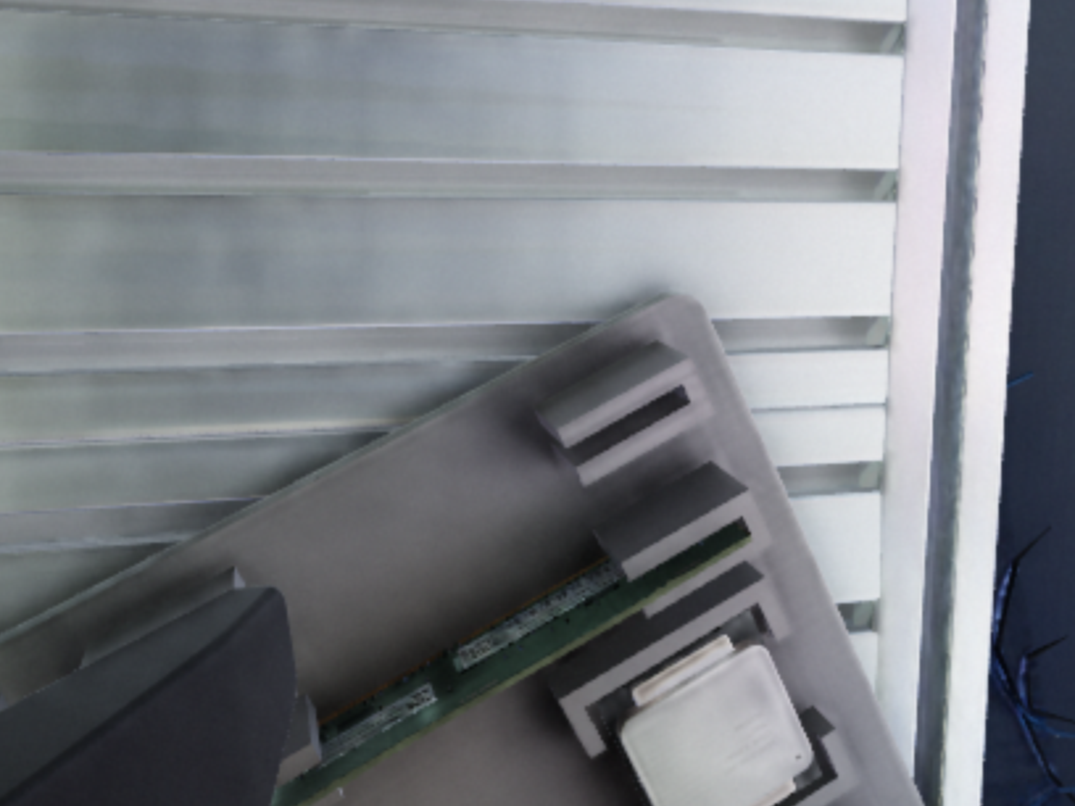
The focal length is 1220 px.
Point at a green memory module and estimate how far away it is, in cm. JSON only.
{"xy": [362, 723], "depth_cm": 27.6}
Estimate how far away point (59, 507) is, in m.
0.273
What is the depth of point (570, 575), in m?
0.303
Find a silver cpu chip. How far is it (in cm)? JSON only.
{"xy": [702, 712], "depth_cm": 30.1}
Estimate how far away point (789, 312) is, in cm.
32.3
